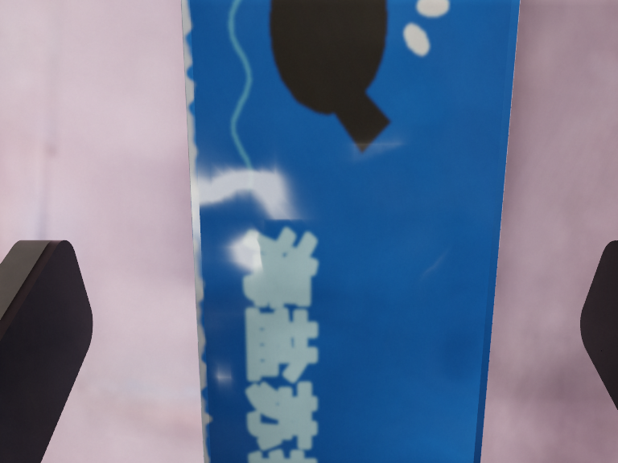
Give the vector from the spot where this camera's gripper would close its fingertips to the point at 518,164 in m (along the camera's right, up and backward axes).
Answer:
(0.043, 0.021, -0.032)

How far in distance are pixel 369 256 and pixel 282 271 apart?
0.013 m

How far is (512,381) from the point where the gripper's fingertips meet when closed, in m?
0.074

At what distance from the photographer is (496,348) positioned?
146mm

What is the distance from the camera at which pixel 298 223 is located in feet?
0.273

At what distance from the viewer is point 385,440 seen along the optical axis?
0.092m

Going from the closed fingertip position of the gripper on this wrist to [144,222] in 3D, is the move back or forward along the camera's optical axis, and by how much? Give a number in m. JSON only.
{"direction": "forward", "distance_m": 0.036}

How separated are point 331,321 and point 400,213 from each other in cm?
1.9

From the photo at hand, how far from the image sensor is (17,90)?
0.131 metres

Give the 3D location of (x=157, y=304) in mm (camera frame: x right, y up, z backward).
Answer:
(-37, -18, -144)

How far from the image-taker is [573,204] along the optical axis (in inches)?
5.38

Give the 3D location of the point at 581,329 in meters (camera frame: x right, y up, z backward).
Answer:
(0.047, -0.017, -0.102)

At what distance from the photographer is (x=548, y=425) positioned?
152 millimetres

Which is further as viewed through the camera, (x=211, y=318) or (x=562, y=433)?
(x=562, y=433)

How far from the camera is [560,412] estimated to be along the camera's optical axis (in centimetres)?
15.1

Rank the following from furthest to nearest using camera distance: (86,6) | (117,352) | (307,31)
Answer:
(117,352)
(86,6)
(307,31)

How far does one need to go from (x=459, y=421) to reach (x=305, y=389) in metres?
0.025

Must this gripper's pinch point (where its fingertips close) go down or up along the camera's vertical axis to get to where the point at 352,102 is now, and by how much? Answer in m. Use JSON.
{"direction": "up", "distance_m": 0.023}

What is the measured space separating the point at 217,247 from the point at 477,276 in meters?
0.038

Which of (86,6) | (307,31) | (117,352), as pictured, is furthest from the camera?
(117,352)

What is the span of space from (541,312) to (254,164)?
9.5 cm

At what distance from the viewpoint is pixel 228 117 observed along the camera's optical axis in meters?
0.080

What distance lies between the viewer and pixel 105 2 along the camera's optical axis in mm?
126

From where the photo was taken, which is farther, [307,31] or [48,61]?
[48,61]

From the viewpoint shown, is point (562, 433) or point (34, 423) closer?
point (34, 423)

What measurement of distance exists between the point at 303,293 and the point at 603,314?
4.9cm

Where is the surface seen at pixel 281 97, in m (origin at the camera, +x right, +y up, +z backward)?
(-0.004, 0.018, -0.079)
